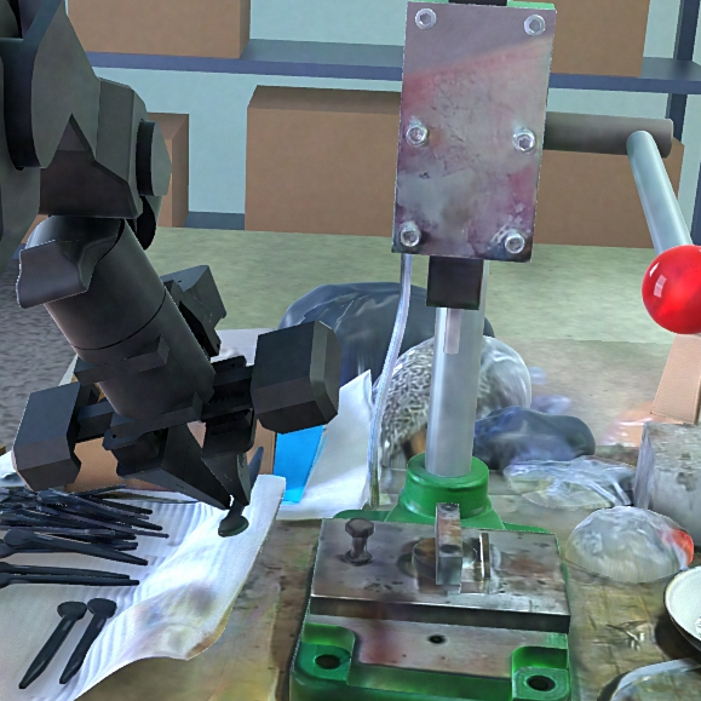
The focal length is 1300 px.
So how far is the clear plastic bag @ (x=625, y=538) from the crumpled film @ (x=572, y=480)?
A: 12.5 cm
B: 21.5 cm
C: 63.7 cm
D: 37.0 cm
A
Which lies at the greater depth: the clear plastic bag @ (x=625, y=538) or the green hand press @ (x=409, y=644)?
A: the green hand press
B: the clear plastic bag
B
How far away does the crumpled film @ (x=572, y=480) sit from the point where this was shot?
A: 100.1 cm
B: 48.1 cm
A
